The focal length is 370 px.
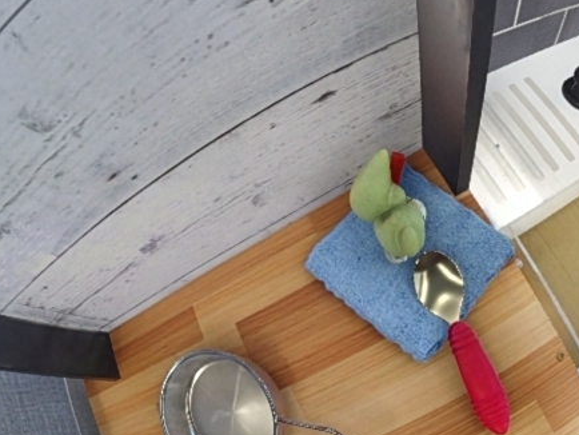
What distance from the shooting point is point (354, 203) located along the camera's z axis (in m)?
0.215

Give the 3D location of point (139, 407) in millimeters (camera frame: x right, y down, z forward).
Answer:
(-140, 160, 276)

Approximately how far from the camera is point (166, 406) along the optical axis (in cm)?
23.9

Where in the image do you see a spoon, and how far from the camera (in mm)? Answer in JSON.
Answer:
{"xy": [447, 278], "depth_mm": 216}

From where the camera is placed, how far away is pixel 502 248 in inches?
8.16

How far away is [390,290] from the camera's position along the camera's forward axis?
0.229 m

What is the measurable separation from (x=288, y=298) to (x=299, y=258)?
3.0 cm

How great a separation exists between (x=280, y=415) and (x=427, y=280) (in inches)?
5.18

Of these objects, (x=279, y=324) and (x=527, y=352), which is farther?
(x=279, y=324)

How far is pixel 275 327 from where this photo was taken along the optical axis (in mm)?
256

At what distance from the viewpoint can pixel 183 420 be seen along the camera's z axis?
0.250 meters

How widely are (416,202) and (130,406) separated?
0.293 m

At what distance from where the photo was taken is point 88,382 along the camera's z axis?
0.304 meters

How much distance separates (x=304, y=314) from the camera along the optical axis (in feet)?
0.827

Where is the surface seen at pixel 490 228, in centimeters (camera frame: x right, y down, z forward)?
(13.1, 0.7, 21.4)

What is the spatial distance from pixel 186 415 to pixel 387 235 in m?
0.209

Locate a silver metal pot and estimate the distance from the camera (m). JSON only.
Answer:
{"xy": [211, 431], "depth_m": 0.247}

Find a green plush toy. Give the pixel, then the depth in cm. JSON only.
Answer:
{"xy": [374, 194], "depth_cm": 20.2}

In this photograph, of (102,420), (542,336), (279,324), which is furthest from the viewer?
(102,420)

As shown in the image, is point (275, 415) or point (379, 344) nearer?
point (275, 415)
